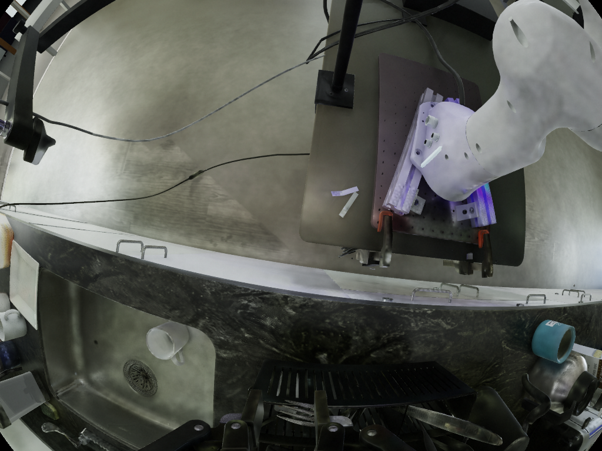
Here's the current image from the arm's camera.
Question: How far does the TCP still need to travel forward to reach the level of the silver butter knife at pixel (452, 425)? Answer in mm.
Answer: To be level with the silver butter knife at pixel (452, 425), the gripper must still advance 22 mm.

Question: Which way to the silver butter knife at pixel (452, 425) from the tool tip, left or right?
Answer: With respect to the fingers, the silver butter knife at pixel (452, 425) is located on the right.

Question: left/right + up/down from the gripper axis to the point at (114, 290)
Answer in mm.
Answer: In the gripper's own frame, pointing the fingers straight at the point at (114, 290) calls for a shift of 336 mm left and 14 mm up.

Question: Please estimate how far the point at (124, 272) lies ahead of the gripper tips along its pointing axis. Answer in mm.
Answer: Depth-wise, along the approach, the point at (124, 272) lies in front of the fingers by 228 mm.

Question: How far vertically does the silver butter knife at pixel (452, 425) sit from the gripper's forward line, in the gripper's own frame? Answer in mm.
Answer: The TCP, moving up or down in the tool frame to center on the silver butter knife at pixel (452, 425), needs to go 72 mm down.

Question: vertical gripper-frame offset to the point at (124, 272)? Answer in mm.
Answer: In the gripper frame, the vertical correction needed to align with the point at (124, 272) is 52 mm up.

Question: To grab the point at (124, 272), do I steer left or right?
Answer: To line up with the point at (124, 272), the gripper must shift left.

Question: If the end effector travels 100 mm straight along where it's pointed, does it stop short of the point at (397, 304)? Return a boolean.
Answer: true

